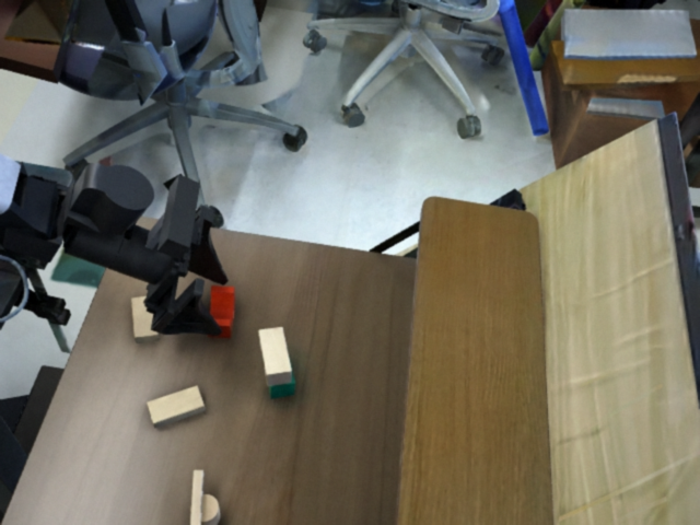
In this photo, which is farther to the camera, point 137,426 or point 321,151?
point 321,151

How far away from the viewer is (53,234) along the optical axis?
780 mm

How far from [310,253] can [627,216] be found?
0.42m

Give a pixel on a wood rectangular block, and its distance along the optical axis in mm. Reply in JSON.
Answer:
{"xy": [163, 411], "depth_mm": 842}

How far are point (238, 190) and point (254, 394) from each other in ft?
3.91

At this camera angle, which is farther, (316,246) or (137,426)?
(316,246)

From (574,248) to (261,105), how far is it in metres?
1.53

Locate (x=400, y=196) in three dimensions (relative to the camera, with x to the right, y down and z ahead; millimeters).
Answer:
(142, -185, 2052)

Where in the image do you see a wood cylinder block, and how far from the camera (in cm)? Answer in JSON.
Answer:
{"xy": [213, 509], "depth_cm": 76.6}

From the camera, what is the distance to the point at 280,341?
33.93 inches

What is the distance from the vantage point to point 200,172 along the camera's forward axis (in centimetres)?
203.2

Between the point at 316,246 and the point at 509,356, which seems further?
the point at 316,246

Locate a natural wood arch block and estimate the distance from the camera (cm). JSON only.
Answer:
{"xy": [273, 357], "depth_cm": 84.9}

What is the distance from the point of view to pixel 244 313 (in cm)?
95.1

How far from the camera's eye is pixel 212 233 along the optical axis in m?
1.03

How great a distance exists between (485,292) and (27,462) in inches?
21.37

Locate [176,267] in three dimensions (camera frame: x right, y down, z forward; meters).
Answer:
(-0.190, 0.005, 0.808)

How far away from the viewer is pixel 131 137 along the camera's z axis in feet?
6.85

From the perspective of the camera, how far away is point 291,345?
0.93 meters

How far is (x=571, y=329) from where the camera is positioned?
80.2 centimetres
